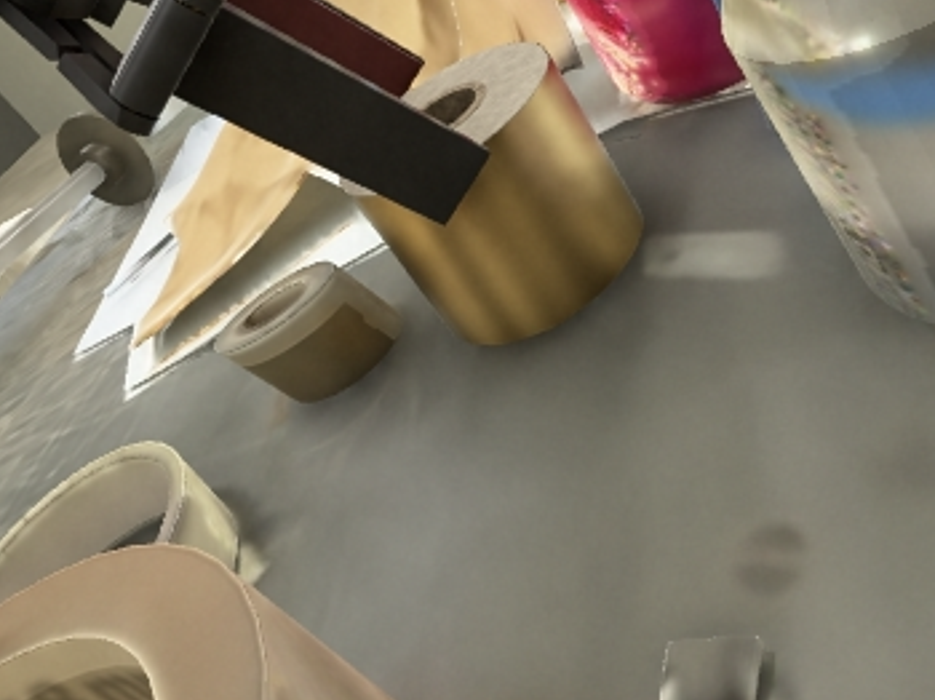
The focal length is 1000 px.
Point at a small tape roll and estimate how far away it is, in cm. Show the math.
Location: (316, 324)
Endpoints: (272, 384), (352, 277)
Apparent size = sqrt((352 - 272)**2 + (384 - 277)**2) = 134 px
Real size ~ 4.3 cm
Depth = focal length * real size / apparent size = 1000 * 4.3 / 134 = 32.1 cm
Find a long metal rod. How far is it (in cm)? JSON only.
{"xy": [116, 169], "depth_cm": 61.3}
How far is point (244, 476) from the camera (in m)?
0.324
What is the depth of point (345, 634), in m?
0.245
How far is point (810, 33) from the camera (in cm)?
18.9
